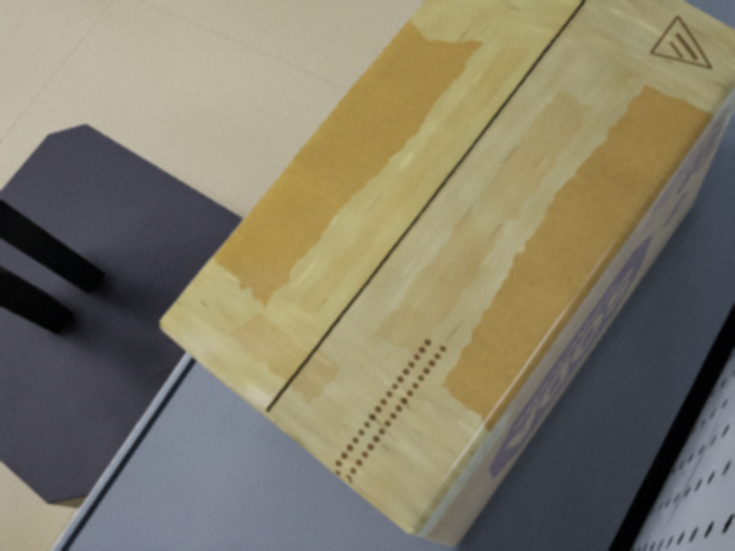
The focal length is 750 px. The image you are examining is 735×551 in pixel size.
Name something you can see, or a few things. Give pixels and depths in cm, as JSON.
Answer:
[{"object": "brown cardboard box", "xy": [454, 185], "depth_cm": 32.0}]

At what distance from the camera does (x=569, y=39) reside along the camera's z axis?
0.33 meters

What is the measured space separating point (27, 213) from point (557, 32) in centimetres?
142.6

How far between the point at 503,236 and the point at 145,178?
1.31m

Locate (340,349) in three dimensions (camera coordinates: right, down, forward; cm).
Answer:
(-1.1, 3.0, 30.4)

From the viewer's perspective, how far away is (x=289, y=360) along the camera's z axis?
1.014ft

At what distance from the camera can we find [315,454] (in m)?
0.31

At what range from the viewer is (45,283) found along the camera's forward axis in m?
1.46

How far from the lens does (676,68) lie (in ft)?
1.08

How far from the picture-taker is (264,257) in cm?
33.5

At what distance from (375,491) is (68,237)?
53.29 inches

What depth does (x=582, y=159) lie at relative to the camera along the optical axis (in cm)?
31.9

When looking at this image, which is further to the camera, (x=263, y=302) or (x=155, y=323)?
(x=155, y=323)

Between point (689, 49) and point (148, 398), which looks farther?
point (148, 398)

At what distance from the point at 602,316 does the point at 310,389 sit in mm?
175

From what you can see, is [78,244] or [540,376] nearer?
[540,376]

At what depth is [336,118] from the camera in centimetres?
35.9

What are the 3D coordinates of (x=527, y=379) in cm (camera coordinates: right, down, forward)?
(6.4, 4.1, 30.1)
